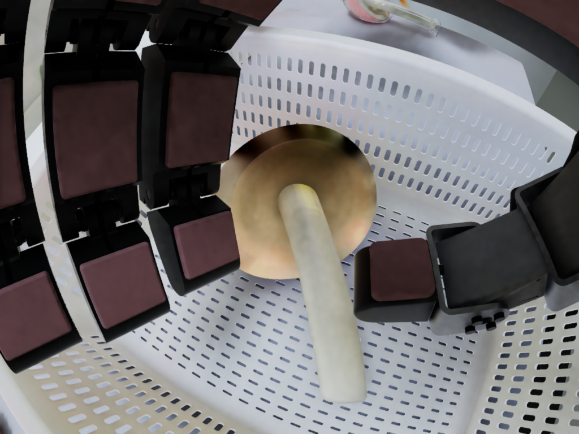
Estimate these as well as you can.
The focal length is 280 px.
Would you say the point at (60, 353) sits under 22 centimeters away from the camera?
Yes
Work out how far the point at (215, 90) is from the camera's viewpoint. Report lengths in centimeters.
7.8 centimeters
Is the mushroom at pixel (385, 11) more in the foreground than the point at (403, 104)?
No
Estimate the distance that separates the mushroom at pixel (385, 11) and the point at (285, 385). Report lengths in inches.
19.7 inches
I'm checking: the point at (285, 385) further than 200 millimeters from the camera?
No
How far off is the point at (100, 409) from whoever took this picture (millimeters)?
142 millimeters
